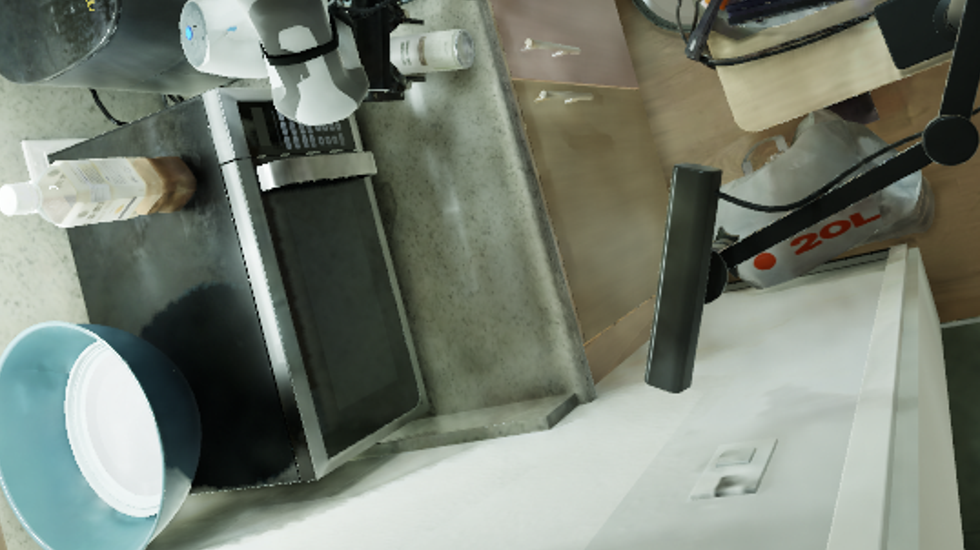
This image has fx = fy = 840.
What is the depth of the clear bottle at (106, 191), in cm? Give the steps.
Physical span ≈ 18.3 cm
Endpoints: (38, 195), (196, 186)
Span in the image = √((196 − 38)² + (195 − 186)²) = 158 px
Depth = focal length × physical span / span in the image = 840 × 18.3 / 158 = 97.3 cm
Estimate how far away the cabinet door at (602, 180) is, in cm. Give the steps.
Physical span ≈ 40.6 cm
Endpoints: (576, 85), (637, 306)
Span in the image = √((637 − 576)² + (306 − 85)²) = 229 px
Depth = focal length × physical span / span in the image = 840 × 40.6 / 229 = 148.9 cm
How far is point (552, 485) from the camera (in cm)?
83.9
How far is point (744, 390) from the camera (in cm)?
99.4
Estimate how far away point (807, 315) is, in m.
1.328
